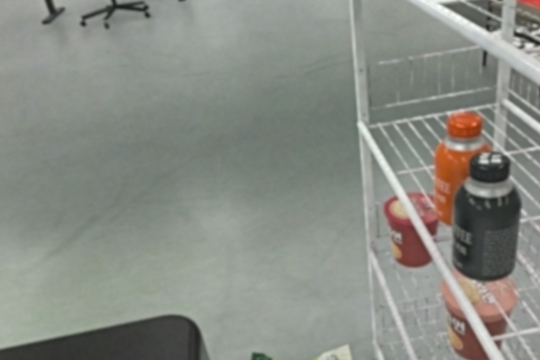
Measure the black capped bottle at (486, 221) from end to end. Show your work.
Real size: about 13.3 cm
Edge pixels: (483, 282), (490, 151)
Size in the image = sqrt((490 - 483)^2 + (282 - 151)^2) = 131 px
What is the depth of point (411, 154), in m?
2.024
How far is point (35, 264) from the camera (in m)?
1.738
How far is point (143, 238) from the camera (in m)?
1.781
